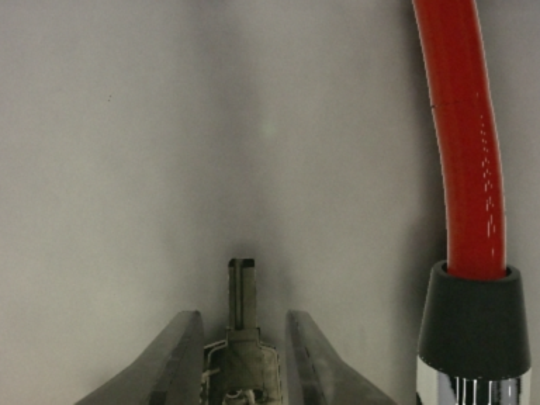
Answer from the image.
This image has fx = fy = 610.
I'd like the distance from the camera to the surface at column 123, row 117. Tell me briefly.
About 14.7 cm.

quick q: the red cable lock at column 452, row 349 under 6 cm from the cam? Write 1 for yes and 0 for no.
0

How far does the surface at column 218, row 179 lie from the point of view of this shot? Tell me briefly.
Around 15.1 cm.

Please compute the straight-line distance between the surface at column 426, row 346 and the surface at column 218, row 179. Tell me briefly.
Close to 6.4 cm.

